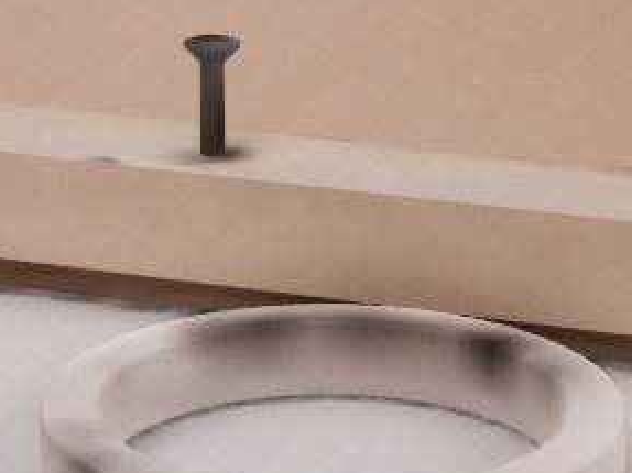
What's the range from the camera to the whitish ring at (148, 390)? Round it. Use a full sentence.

The camera is separated from the whitish ring at (148, 390) by 38 cm.

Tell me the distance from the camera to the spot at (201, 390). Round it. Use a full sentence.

Looking through the camera, the spot at (201, 390) is about 38 cm away.

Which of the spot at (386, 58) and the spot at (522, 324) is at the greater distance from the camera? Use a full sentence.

In terms of distance to the camera, between the spot at (386, 58) and the spot at (522, 324) the larger belongs to the spot at (386, 58).

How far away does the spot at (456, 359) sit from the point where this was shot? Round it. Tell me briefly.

The camera depth at the spot at (456, 359) is 38 cm.

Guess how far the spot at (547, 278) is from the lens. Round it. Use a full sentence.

From the lens, the spot at (547, 278) is about 40 cm away.

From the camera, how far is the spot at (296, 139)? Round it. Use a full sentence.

Relative to the camera, the spot at (296, 139) sits at a depth of 42 cm.

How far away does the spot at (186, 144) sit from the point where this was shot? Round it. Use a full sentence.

Relative to the camera, the spot at (186, 144) sits at a depth of 42 cm.

